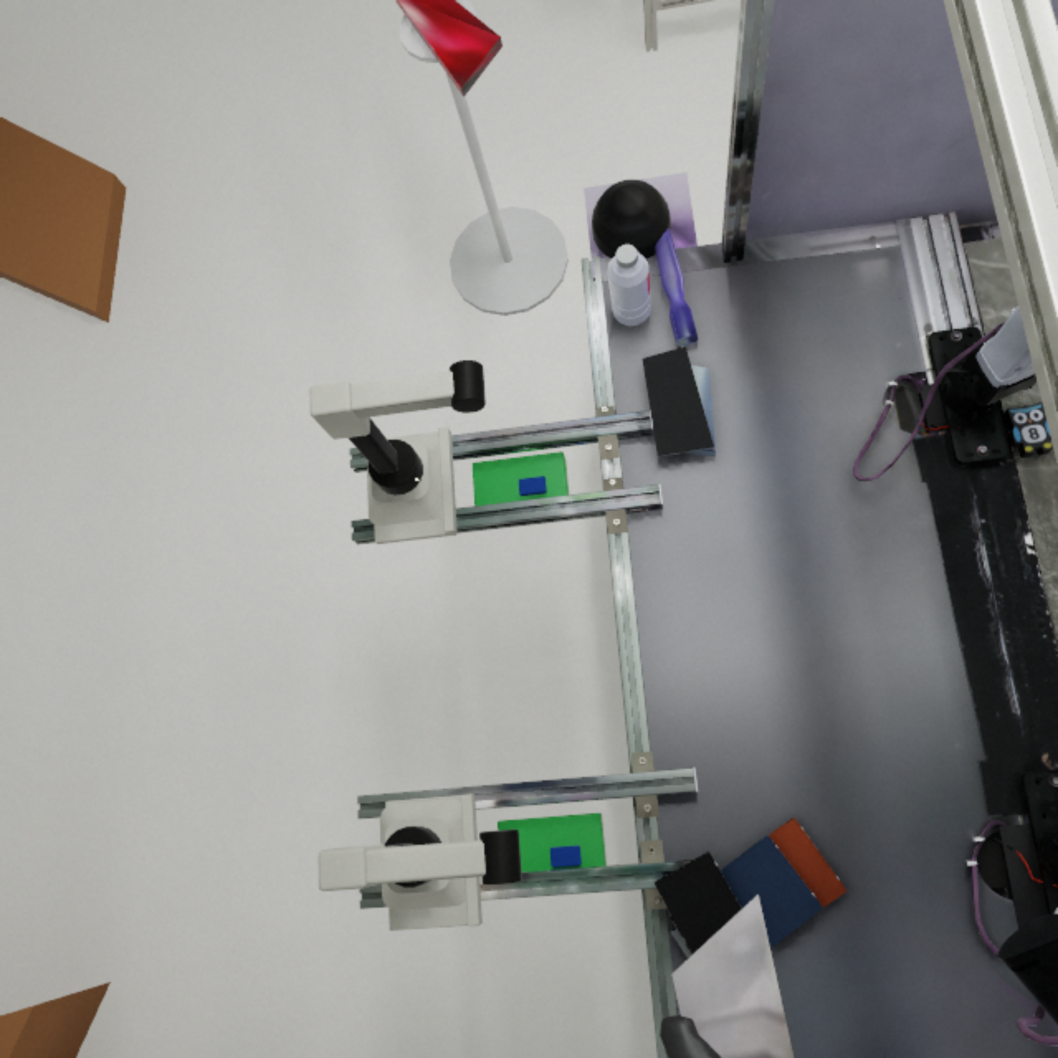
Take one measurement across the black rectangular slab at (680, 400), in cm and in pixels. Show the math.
True span ~ 7.4 cm
Edge pixels: (649, 406), (700, 397)
Span in the image = sqrt((700 - 649)**2 + (406 - 397)**2) = 52 px
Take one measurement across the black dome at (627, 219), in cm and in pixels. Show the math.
True span ~ 12.0 cm
Edge pixels: (591, 219), (670, 219)
Span in the image = 670 - 591 = 79 px
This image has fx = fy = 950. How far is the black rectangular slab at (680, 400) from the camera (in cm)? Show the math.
Distance = focal length * true span / span in the image = 950 * 7.4 / 52 = 135.2 cm
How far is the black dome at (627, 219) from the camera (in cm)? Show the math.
Distance = focal length * true span / span in the image = 950 * 12.0 / 79 = 144.3 cm
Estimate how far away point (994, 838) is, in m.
1.187
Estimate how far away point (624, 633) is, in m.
1.324
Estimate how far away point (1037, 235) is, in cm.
37.0
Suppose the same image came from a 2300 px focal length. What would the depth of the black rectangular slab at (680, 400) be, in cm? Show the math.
Distance = focal length * true span / span in the image = 2300 * 7.4 / 52 = 327.3 cm
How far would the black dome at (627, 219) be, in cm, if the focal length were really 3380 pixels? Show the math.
Distance = focal length * true span / span in the image = 3380 * 12.0 / 79 = 513.4 cm
